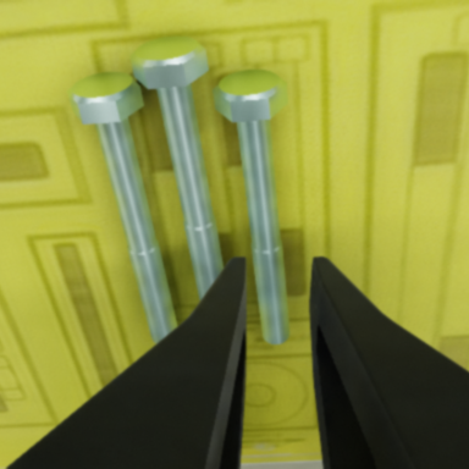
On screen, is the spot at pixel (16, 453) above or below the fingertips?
below

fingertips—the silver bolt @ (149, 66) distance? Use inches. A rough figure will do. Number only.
2

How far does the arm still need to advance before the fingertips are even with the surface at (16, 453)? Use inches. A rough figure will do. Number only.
1

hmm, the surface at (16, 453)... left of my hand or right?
left

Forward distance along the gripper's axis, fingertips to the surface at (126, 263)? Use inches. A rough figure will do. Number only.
1

